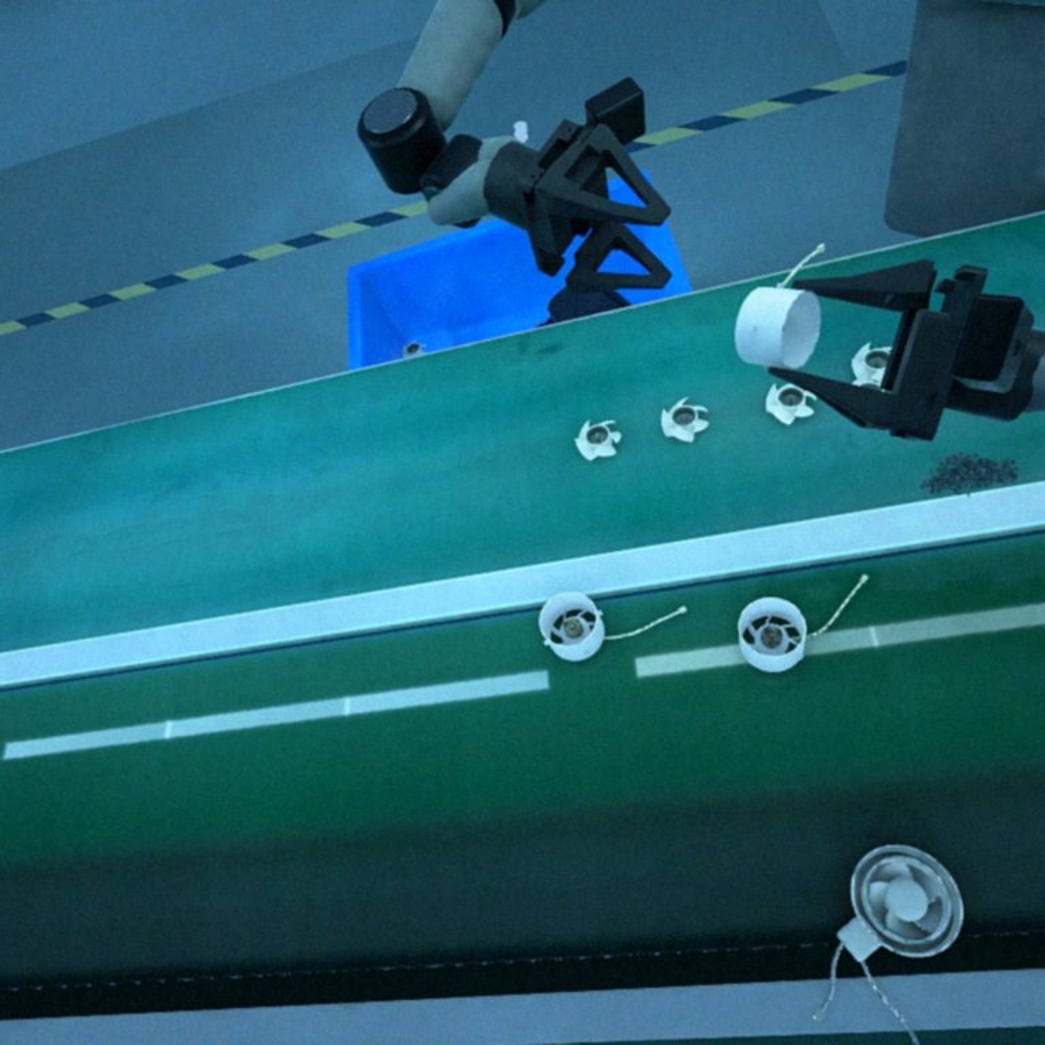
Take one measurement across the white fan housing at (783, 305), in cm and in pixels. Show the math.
Real size ≈ 5.3 cm
Endpoints: (743, 304), (820, 307)
Size in pixels = √((820 − 743)² + (307 − 304)²) = 77 px
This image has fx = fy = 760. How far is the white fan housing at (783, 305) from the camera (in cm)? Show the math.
Distance = focal length × real size ÷ size in pixels = 760 × 5.3 ÷ 77 = 52.3 cm
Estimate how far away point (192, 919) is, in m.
0.635
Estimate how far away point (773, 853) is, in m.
0.546
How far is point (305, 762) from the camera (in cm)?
67.8
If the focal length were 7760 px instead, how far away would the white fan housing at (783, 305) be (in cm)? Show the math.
Distance = focal length × real size ÷ size in pixels = 7760 × 5.3 ÷ 77 = 534.1 cm
